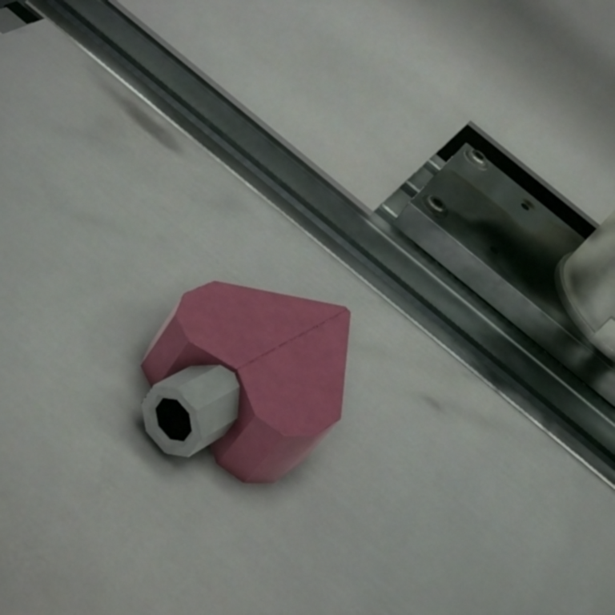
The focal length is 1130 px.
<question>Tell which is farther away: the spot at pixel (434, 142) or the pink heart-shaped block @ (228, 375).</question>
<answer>The spot at pixel (434, 142), it's more distant.</answer>
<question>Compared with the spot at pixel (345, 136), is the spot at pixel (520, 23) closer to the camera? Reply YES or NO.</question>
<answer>NO</answer>
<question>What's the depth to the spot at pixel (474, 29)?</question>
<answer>Roughly 640 millimeters.</answer>
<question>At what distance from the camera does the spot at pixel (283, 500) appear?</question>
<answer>326 millimeters, roughly.</answer>
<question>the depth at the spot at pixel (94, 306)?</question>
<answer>That's 339 millimeters.</answer>
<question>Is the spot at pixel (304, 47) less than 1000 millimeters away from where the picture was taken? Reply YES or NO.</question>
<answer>YES</answer>
